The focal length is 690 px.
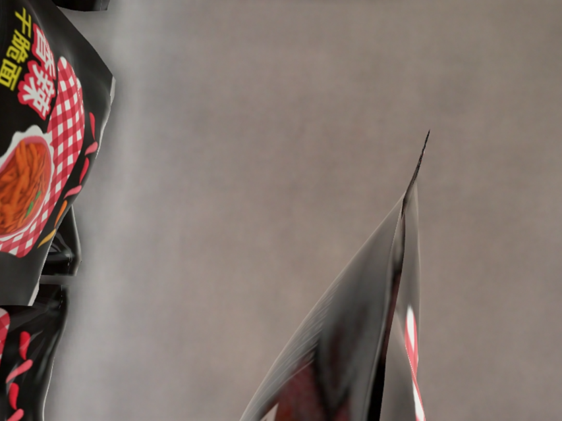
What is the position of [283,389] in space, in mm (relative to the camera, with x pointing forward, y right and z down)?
(119, 0, 31)

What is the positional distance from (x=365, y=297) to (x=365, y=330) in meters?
0.012

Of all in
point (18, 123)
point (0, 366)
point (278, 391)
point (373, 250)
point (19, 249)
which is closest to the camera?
point (278, 391)

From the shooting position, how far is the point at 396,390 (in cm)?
11.5

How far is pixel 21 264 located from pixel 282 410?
0.246 meters

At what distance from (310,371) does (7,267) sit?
23.6 cm

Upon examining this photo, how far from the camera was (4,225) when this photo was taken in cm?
29.2

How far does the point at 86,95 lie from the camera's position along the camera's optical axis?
0.361 meters

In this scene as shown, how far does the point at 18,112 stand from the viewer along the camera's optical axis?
0.295 meters

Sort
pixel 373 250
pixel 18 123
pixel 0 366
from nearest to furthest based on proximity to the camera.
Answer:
pixel 373 250 < pixel 18 123 < pixel 0 366

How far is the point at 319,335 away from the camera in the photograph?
0.128 meters

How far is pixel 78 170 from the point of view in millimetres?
353

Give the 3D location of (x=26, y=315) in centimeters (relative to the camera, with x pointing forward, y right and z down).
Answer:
(39.4, -14.7, 6.1)

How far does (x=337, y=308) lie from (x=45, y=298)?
30.9cm

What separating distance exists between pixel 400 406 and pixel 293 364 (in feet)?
0.068

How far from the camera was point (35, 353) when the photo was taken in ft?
1.276

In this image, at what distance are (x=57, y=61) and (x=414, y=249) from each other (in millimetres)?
227

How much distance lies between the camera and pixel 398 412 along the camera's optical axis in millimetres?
114

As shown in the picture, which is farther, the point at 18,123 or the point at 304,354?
the point at 18,123

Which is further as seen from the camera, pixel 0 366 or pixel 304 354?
pixel 0 366

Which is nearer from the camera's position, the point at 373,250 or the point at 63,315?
the point at 373,250

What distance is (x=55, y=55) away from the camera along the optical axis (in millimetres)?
325

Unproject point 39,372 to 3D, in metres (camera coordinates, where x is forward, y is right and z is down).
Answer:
(0.391, -0.138, 0.093)
